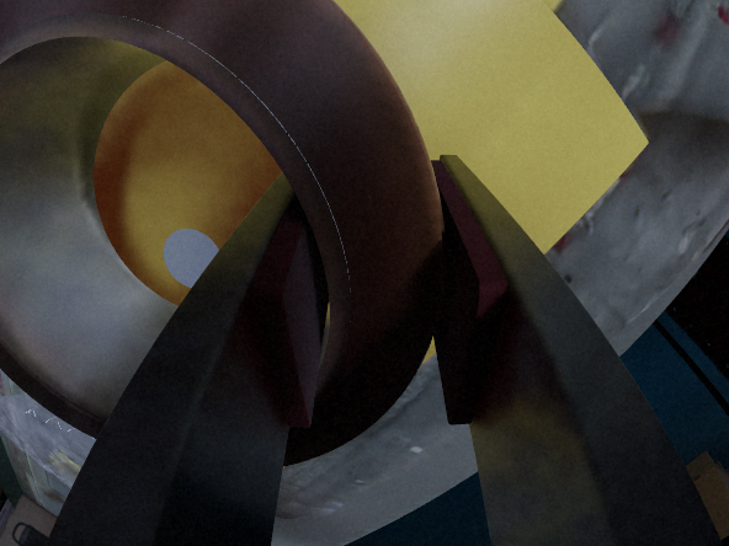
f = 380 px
quick q: the surface at x=116, y=175 under 300 mm from the cam? Answer yes or no. Yes.
What's farther from the viewpoint: the surface at x=124, y=225 or the surface at x=415, y=252? Reply in plain English. Farther: the surface at x=124, y=225
Is the surface at x=727, y=340 further away from the camera than the surface at x=457, y=37? Answer yes or no. Yes.
depth from camera for the surface at x=507, y=155
Reply in plain English. 111 mm from the camera.
